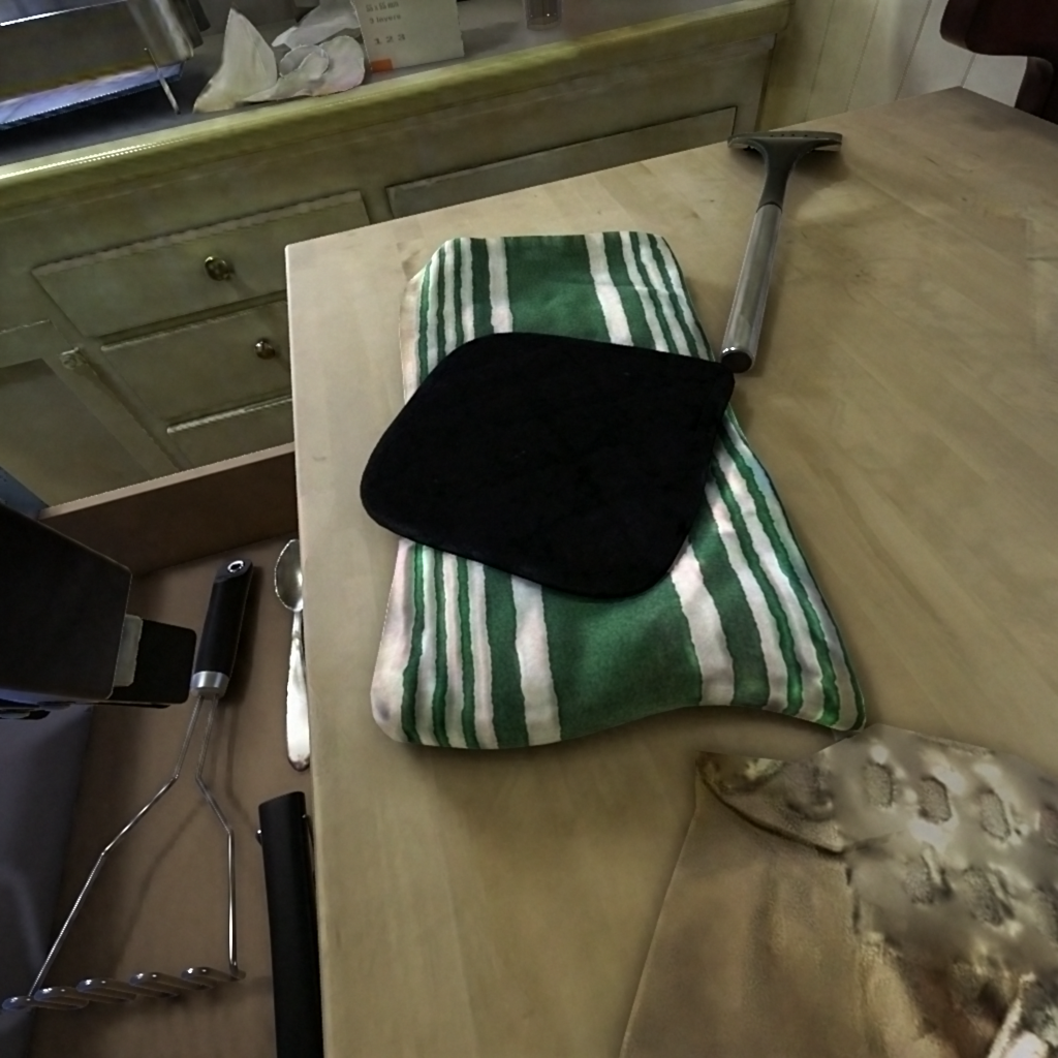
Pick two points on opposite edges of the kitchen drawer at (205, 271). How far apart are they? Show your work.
Physical size ≈ 11.4 cm
Opposite edges: (195, 227), (214, 306)
Size in pixels = √((214 − 195)² + (306 − 227)²) = 81 px
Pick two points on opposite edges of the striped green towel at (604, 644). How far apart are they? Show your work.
Physical size ≈ 16.9 cm
Opposite edges: (387, 734), (807, 562)
Size in pixels = √((807 − 387)² + (734 − 562)²) = 454 px
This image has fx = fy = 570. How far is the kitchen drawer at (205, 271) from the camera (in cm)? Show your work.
Depth = focal length × physical size ÷ size in pixels = 570 × 11.4 ÷ 81 = 80.2 cm
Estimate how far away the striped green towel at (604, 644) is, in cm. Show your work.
Depth = focal length × physical size ÷ size in pixels = 570 × 16.9 ÷ 454 = 21.2 cm
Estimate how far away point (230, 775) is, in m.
0.408
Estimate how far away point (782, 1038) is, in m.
0.161
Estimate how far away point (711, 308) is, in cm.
37.5
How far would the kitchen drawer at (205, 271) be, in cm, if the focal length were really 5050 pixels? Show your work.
Depth = focal length × physical size ÷ size in pixels = 5050 × 11.4 ÷ 81 = 710.7 cm
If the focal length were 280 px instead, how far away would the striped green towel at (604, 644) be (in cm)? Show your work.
Depth = focal length × physical size ÷ size in pixels = 280 × 16.9 ÷ 454 = 10.4 cm
